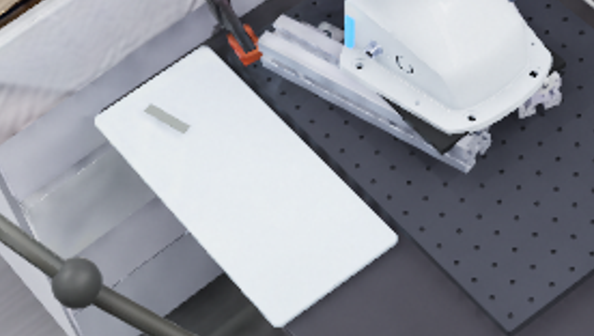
I'd like to know the distance between the white rectangular slab at x=216, y=141 and the surface at x=121, y=115.
Answer: 0.11 m.
What's the distance from my viewpoint to the surface at x=26, y=160?
Answer: 1.91 m.
The surface at x=26, y=160 from the surface at x=16, y=296, distance?
Answer: 0.65 m.
